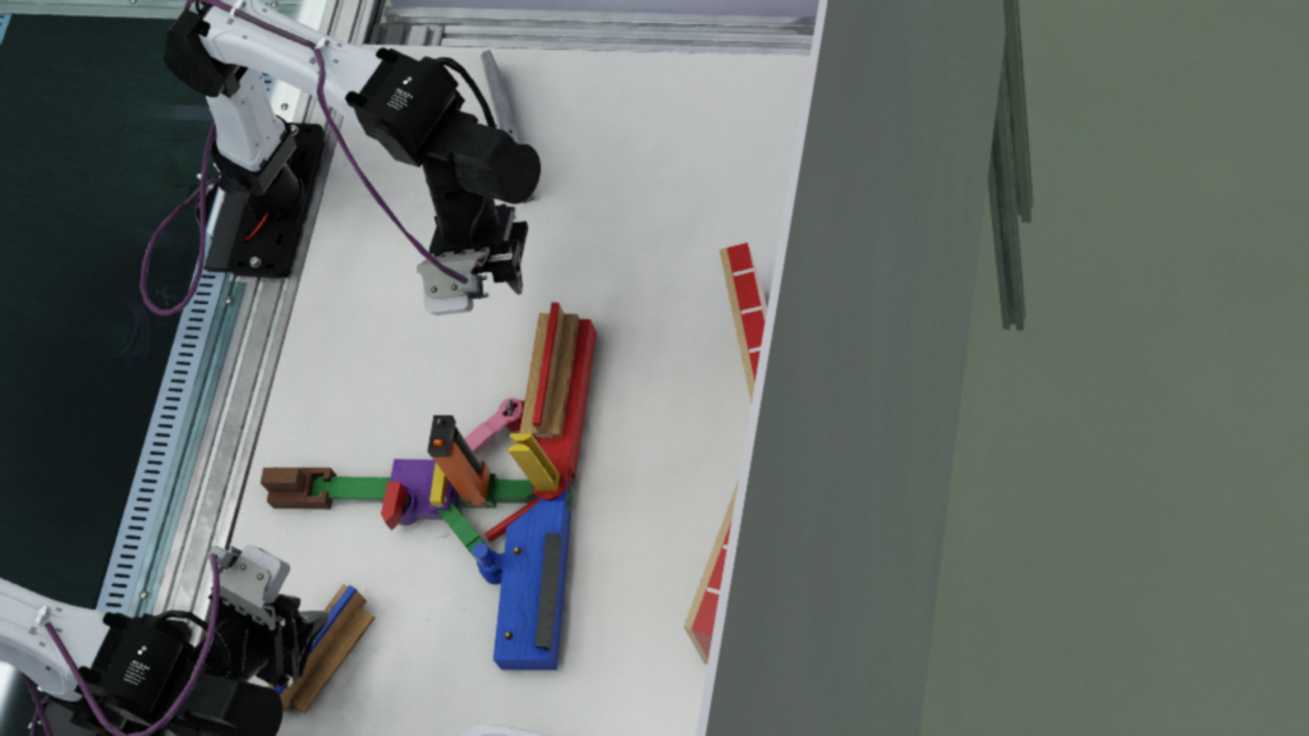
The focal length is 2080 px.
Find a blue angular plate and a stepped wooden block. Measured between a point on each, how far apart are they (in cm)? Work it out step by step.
Blue angular plate: pixel (520, 616), depth ≈ 207.8 cm
Stepped wooden block: pixel (561, 334), depth ≈ 219.8 cm
Offset in the image plane ≈ 28.6 cm
Depth offset = 219.8 - 207.8 = 12.0 cm
Distance = √(offset in the image plane² + depth offset²) = √(28.6² + 12.0²) = 31.0 cm
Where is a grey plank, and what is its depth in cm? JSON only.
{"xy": [504, 115], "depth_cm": 233.8}
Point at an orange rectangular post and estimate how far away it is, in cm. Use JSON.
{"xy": [460, 481], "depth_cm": 211.2}
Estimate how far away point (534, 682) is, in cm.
207.9
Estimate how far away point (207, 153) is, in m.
2.231
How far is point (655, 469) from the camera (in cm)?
215.7
